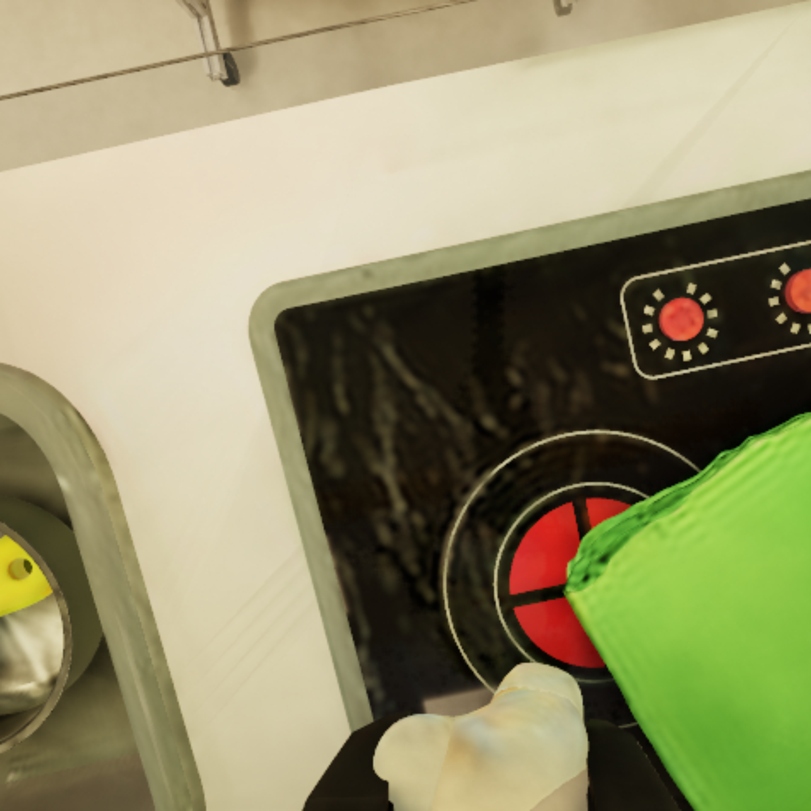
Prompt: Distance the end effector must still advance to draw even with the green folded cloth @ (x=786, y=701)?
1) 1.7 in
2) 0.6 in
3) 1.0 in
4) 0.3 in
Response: 1) 1.7 in

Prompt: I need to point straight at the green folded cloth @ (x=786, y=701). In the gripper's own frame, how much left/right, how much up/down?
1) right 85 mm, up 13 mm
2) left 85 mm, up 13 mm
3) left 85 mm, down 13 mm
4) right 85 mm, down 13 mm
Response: 4) right 85 mm, down 13 mm

